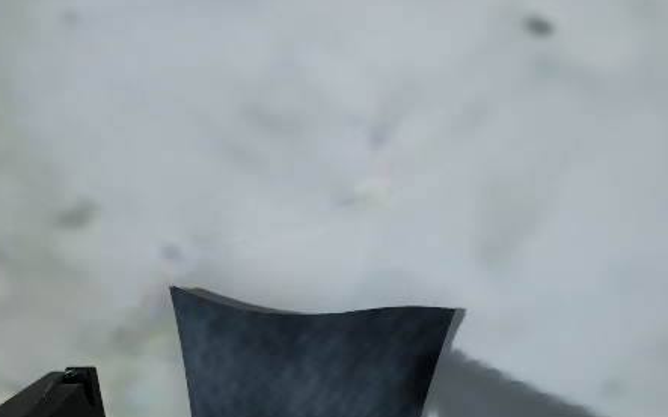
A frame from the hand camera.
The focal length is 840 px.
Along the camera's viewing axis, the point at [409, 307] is 162mm out.
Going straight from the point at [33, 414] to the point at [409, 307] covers 88mm.
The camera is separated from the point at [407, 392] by 172mm.
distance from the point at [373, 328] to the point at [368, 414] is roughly 20mm
